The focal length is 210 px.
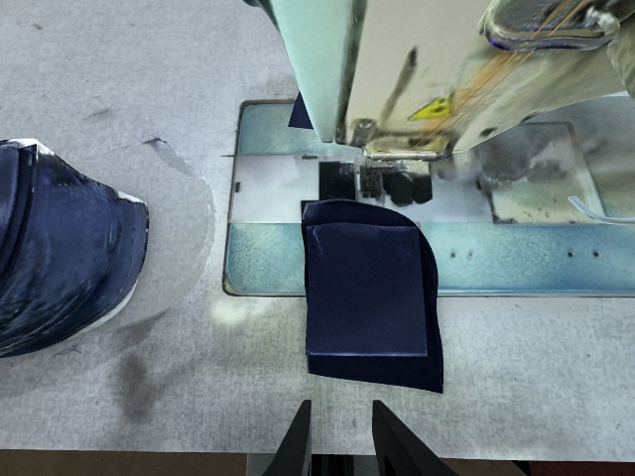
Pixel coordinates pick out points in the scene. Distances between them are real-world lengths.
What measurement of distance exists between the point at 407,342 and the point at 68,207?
9.68 inches

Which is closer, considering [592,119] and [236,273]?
[236,273]

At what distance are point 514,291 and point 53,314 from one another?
1.055ft

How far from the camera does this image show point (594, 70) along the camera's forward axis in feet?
0.187

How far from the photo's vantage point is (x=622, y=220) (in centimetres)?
7.7

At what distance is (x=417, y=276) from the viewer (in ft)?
0.522

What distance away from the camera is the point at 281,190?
18.5 centimetres

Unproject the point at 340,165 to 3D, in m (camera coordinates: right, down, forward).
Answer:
(0.021, -0.065, 0.189)

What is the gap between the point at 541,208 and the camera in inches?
7.08

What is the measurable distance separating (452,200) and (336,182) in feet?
0.327

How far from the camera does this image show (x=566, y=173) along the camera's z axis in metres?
0.187

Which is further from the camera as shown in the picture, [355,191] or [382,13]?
[355,191]

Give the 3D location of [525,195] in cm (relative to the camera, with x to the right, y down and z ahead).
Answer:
(18.1, -3.7, 18.3)

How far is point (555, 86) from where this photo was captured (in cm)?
6.3

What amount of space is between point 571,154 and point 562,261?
105mm

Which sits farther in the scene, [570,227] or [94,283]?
[570,227]

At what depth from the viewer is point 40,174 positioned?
0.127 meters
